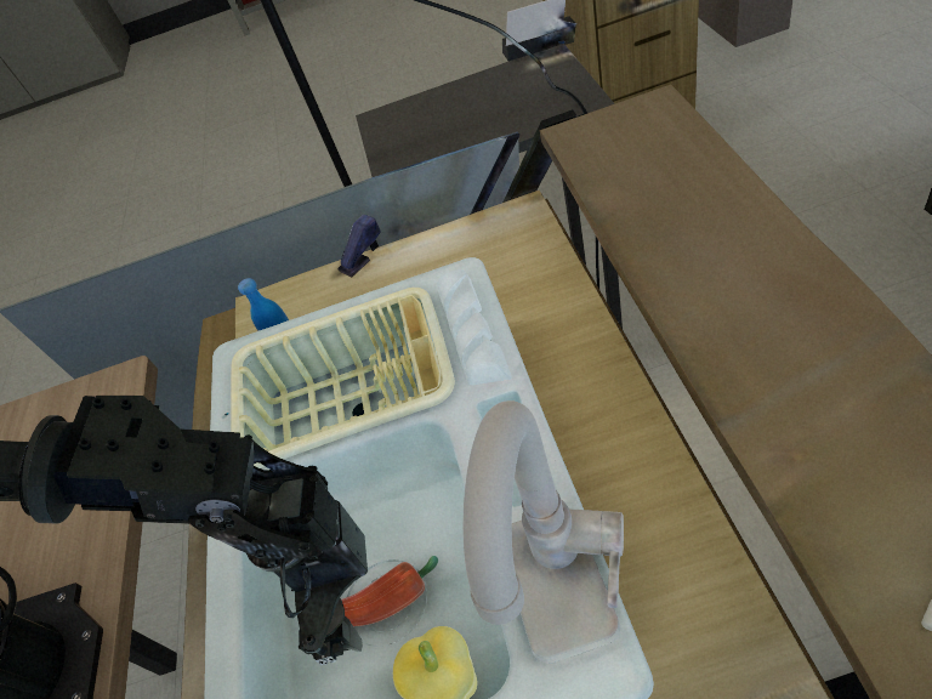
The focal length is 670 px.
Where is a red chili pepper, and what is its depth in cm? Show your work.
Location: (402, 587)
Edge pixels: (383, 574), (404, 607)
Apparent size = sqrt((404 - 383)^2 + (607 - 574)^2) = 39 px
Actual size: about 2.7 cm
Distance = focal length * actual size / apparent size = 670 * 2.7 / 39 = 46.4 cm
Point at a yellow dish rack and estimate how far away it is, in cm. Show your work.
Location: (424, 358)
Edge pixels: (230, 413), (444, 338)
Apparent size = sqrt((444 - 230)^2 + (413 - 338)^2) = 227 px
Actual size: about 18.5 cm
Distance = focal length * actual size / apparent size = 670 * 18.5 / 227 = 54.6 cm
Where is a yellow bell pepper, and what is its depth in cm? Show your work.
Location: (438, 663)
Edge pixels: (394, 662), (472, 662)
Apparent size = 472 - 394 = 78 px
Actual size: about 4.8 cm
Distance = focal length * actual size / apparent size = 670 * 4.8 / 78 = 41.2 cm
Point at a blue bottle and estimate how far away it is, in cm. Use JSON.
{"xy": [260, 308], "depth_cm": 63.6}
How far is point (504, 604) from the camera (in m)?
0.261
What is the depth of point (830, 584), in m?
0.373
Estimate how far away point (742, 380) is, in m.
0.469
